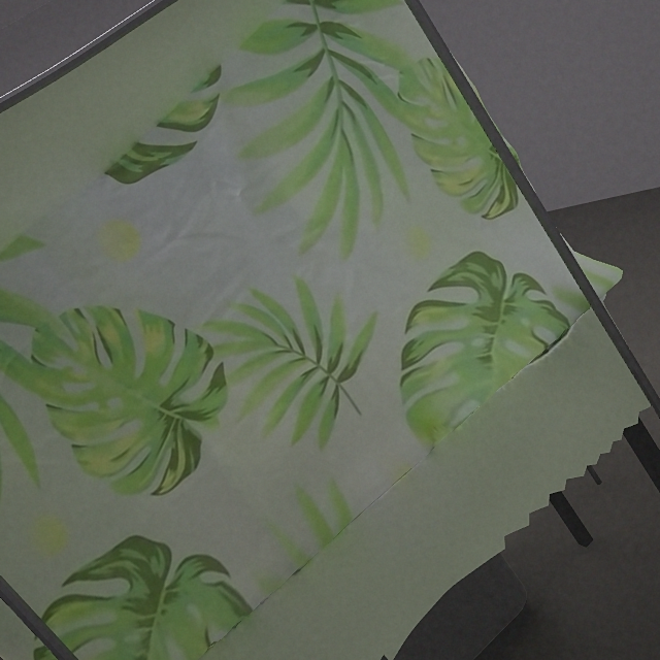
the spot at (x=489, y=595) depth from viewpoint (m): 1.63
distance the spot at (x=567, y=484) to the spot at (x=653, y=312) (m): 0.90
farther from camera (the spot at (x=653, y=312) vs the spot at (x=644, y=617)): spot at (x=653, y=312)
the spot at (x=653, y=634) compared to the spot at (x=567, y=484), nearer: spot at (x=653, y=634)
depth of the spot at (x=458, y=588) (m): 1.61
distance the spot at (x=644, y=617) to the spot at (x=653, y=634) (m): 0.05
